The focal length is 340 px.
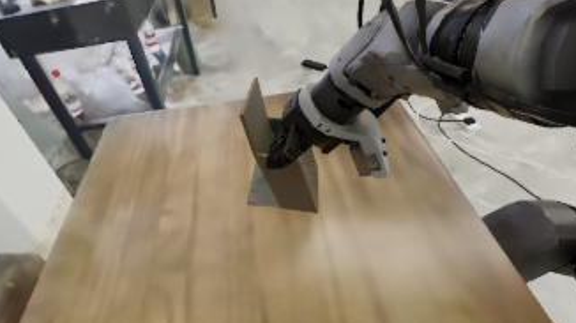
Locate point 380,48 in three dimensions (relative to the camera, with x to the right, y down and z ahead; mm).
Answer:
(52, -78, 240)

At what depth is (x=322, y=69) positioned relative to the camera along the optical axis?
2.157 metres

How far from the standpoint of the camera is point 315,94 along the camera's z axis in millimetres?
326

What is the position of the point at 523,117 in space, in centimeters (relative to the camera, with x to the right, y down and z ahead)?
(9.8, -2.2, 18.1)

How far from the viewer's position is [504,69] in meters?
0.168

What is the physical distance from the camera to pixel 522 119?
7.30 inches

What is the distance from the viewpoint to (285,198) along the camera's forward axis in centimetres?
45.3

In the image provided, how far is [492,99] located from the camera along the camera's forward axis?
0.587 ft

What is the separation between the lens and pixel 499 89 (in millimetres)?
177

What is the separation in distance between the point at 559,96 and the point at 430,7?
3.46 inches

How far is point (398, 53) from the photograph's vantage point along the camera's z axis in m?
0.230

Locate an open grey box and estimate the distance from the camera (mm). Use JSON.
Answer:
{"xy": [260, 131], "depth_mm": 422}
